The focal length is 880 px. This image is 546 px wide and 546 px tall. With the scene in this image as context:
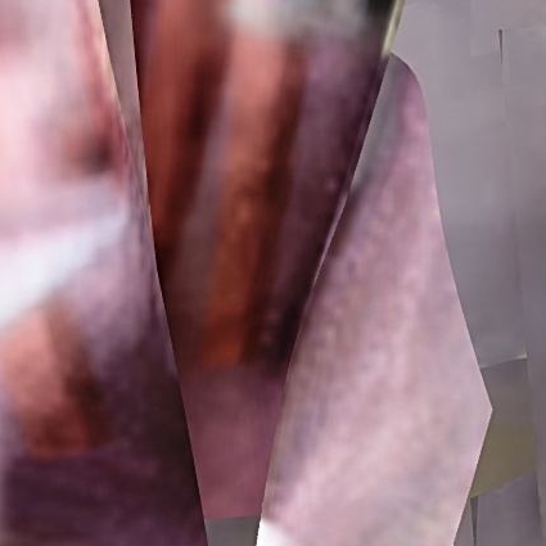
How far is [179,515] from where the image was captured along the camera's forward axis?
0.111 metres

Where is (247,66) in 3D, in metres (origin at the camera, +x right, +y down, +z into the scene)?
(-0.003, -0.023, 0.109)

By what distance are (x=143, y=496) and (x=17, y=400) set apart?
22 millimetres

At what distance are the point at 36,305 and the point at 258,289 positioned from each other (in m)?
0.040

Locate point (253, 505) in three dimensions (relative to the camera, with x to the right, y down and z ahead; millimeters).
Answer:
(-3, 41, 151)

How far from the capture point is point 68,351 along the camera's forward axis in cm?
9.4

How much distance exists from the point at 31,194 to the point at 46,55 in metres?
0.013

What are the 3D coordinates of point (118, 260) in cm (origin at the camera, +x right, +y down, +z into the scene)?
(-1.6, -0.1, 9.5)

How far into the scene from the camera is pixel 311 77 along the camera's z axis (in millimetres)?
113

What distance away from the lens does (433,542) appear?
0.050 m

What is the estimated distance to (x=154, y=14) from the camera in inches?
4.01

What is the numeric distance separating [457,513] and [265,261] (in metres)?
0.077

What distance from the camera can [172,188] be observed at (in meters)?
0.111

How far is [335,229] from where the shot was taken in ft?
0.423

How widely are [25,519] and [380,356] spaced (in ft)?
0.161

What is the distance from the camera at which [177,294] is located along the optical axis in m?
0.119

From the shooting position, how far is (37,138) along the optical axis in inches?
3.45

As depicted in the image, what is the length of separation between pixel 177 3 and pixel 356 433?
5.4cm
